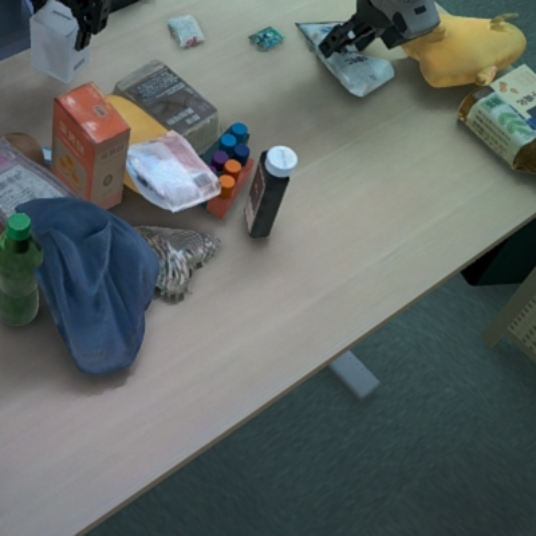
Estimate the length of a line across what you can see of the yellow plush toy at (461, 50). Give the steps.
True span ≈ 20.1 cm
Opposite edges: (403, 50), (523, 50)
Span in pixels = 523 - 403 = 120 px
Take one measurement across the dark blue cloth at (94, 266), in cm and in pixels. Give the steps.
True span ≈ 23.2 cm
Opposite edges: (66, 197), (134, 359)
Span in pixels = sqrt((134 - 66)^2 + (359 - 197)^2) = 176 px
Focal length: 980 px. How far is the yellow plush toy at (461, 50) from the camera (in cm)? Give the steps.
Depth = focal length * true span / span in pixels = 980 * 20.1 / 120 = 164.2 cm
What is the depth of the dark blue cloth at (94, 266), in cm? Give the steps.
Depth = focal length * true span / span in pixels = 980 * 23.2 / 176 = 129.2 cm
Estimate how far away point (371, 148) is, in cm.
155.5
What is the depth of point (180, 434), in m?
1.24
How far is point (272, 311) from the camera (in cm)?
135.9
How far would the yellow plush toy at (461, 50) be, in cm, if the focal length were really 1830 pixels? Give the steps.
Depth = focal length * true span / span in pixels = 1830 * 20.1 / 120 = 306.5 cm
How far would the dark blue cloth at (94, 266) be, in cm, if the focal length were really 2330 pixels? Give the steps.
Depth = focal length * true span / span in pixels = 2330 * 23.2 / 176 = 307.1 cm
